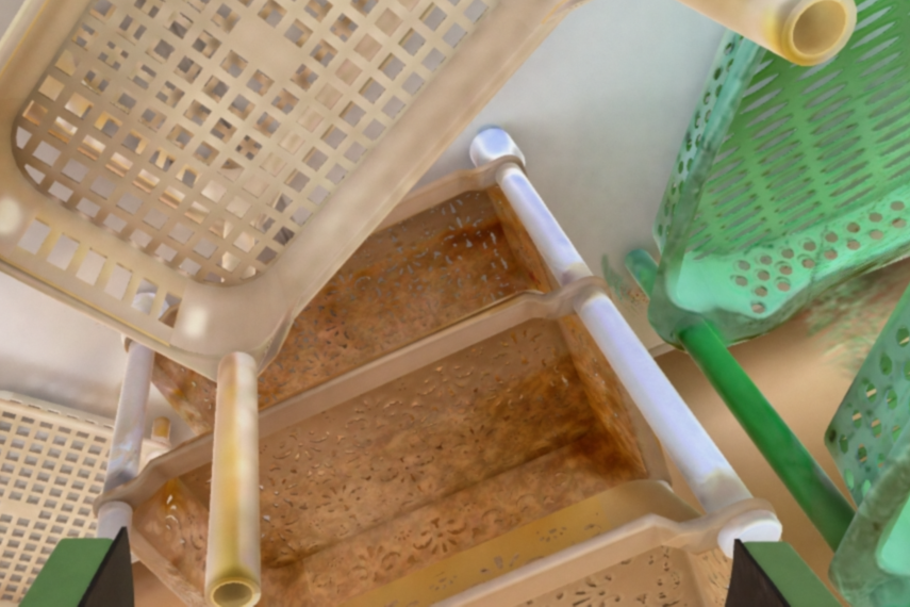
To get the tool pointing straight at pixel [621, 604], which way do I go and by how much, in cm? Shift it 11.0 centimeters right and 18.0 centimeters down.
To get the tool pointing straight at the cream leg near [805, 30], which way do I go and by how much, in cm? Shift it 10.9 centimeters right and 8.0 centimeters up.
To get the tool pointing straight at pixel [432, 42], which way do I go and by how much, in cm? Shift it 1.8 centimeters right and 8.3 centimeters up.
